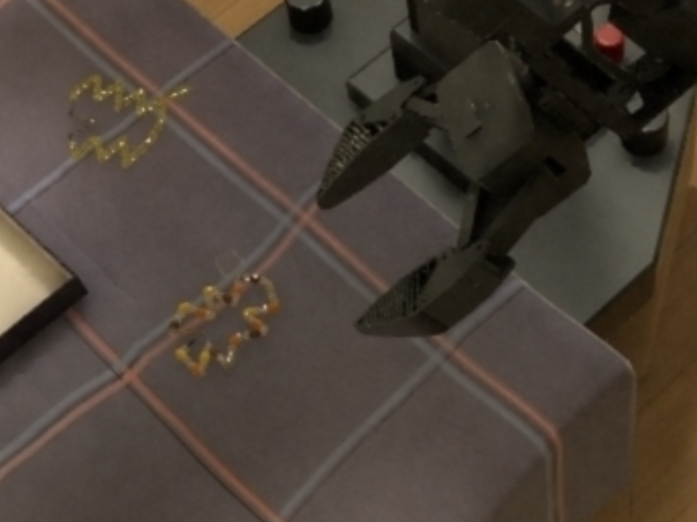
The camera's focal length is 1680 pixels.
Input: Find the distance between the yellow bead necklace located at <94, 141> and the camera.
a) 0.6 meters b) 0.9 meters c) 2.1 meters d) 1.4 meters
Output: d
Input: Tell me the distance from the viewpoint to the mixed colour bead necklace located at <230, 263>.
a) 0.2 meters b) 0.7 meters c) 0.4 meters d) 1.3 meters
Output: d
Input: The spot at pixel <543, 397> to the spot at pixel <80, 72>, how far?
a) 0.2 meters b) 1.1 meters c) 2.3 meters d) 0.5 meters
Output: d
